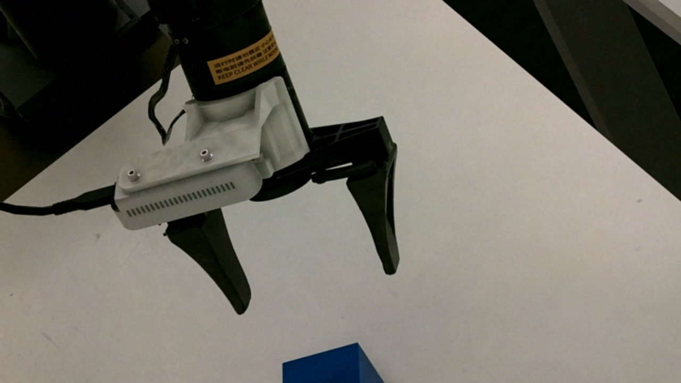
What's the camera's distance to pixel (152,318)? 1.77 metres or so.
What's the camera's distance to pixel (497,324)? 1.66 metres or so.
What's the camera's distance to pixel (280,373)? 1.70 metres or so.
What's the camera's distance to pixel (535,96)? 1.77 metres or so.
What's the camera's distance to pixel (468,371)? 1.64 metres or so.
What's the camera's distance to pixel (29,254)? 1.86 metres or so.
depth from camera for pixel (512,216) About 1.71 metres from the camera.
